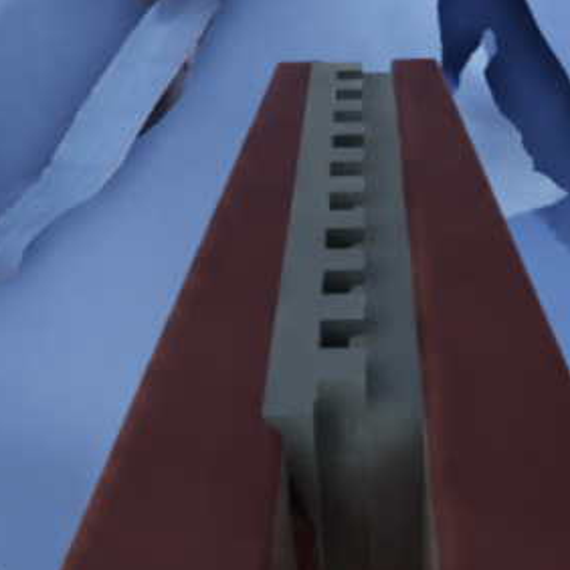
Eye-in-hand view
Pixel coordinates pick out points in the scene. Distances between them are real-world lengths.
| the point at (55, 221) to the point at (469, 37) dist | 13.2cm. |
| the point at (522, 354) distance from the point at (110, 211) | 22.7cm. |
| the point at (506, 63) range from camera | 22.6cm. |
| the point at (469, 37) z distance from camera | 22.6cm. |
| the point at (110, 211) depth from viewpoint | 25.3cm. |
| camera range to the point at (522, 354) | 3.6cm. |
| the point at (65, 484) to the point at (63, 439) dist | 1.8cm. |
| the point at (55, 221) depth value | 26.1cm. |
